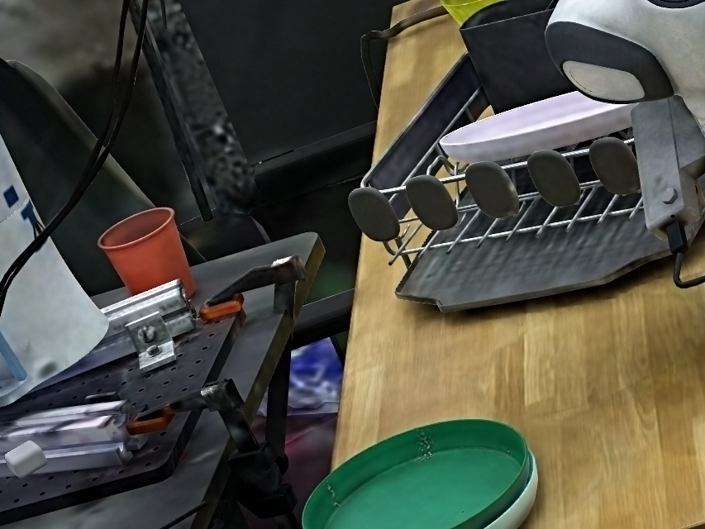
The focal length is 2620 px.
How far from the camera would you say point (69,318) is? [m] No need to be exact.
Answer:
approximately 2.3 metres
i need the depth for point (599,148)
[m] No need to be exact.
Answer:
approximately 2.2 metres
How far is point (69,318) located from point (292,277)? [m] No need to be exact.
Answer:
approximately 0.2 metres
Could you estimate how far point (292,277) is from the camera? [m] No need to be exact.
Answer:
approximately 2.4 metres
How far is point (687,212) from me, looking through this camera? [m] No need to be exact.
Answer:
approximately 2.0 metres
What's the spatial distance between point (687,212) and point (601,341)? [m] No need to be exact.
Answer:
approximately 0.2 metres
